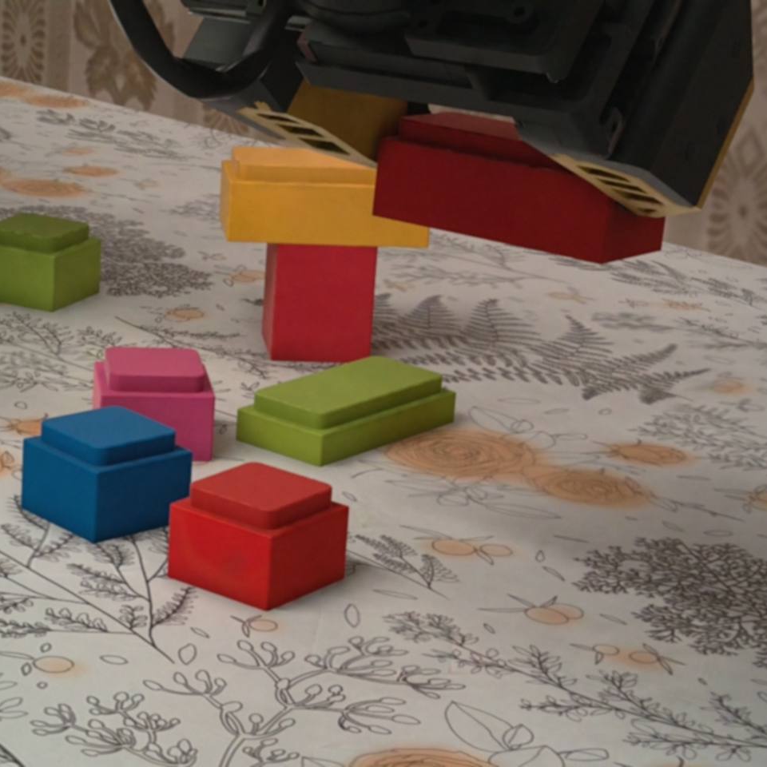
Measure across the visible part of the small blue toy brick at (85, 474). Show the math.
True size ≈ 4.4 cm
Opposite edges: (21, 474), (191, 474)
Size in the image = 191 - 21 = 170 px
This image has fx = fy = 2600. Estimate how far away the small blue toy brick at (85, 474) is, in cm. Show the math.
Depth = focal length × true size / size in the image = 2600 × 4.4 / 170 = 67.3 cm
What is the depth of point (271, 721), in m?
0.56
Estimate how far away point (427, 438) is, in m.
0.76
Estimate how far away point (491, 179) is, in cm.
61.2
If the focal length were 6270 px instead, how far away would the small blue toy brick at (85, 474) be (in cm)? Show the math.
Depth = focal length × true size / size in the image = 6270 × 4.4 / 170 = 162.3 cm
